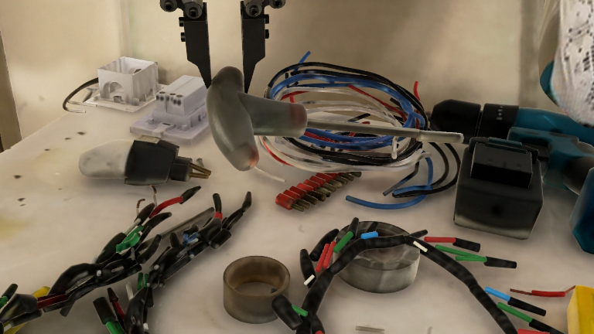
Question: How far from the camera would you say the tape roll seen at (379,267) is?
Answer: 418 millimeters

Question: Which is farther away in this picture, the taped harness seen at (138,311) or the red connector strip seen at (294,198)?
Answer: the red connector strip

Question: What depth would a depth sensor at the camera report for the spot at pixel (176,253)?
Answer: 433 millimeters

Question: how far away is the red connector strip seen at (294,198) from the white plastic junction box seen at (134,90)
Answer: 271 millimeters

